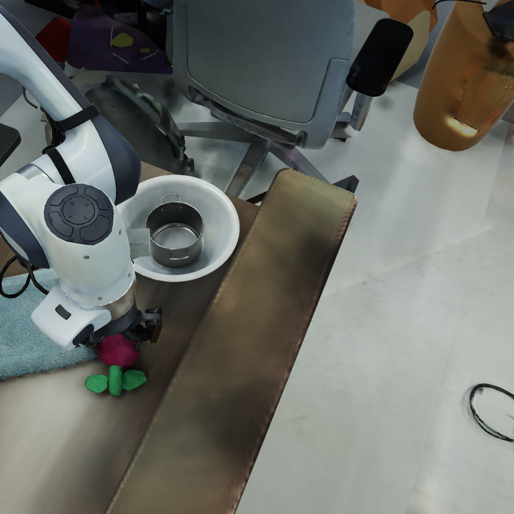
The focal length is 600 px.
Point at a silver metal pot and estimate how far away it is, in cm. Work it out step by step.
Position in the image: (175, 214)
Edges: (155, 260), (193, 207)
Size in the image = √((193 - 155)² + (260 - 207)²) = 65 px
Real size ≈ 10.9 cm
Distance = focal length × real size / size in the image = 600 × 10.9 / 65 = 100.6 cm
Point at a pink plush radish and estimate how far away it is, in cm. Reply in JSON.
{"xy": [120, 352], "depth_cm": 88.1}
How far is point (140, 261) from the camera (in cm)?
98.9
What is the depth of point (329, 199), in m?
0.953
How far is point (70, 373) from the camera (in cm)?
89.7
